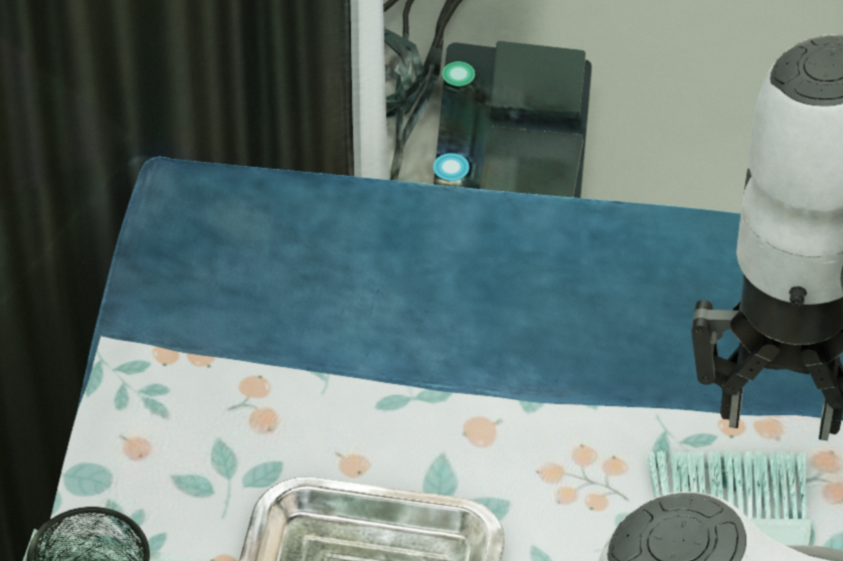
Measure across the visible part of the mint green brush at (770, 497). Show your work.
Real span ≈ 4.5 cm
Edge pixels: (746, 500), (805, 495)
Span in the image = √((805 − 746)² + (500 − 495)²) = 59 px
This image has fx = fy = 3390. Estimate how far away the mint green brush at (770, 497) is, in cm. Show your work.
Distance from the camera = focal length × real span / span in the image = 3390 × 4.5 / 59 = 258.6 cm
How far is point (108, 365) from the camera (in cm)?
259.9
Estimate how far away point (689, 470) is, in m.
2.551
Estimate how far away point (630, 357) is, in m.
2.624
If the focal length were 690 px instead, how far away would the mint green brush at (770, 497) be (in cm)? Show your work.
Distance from the camera = focal length × real span / span in the image = 690 × 4.5 / 59 = 52.6 cm
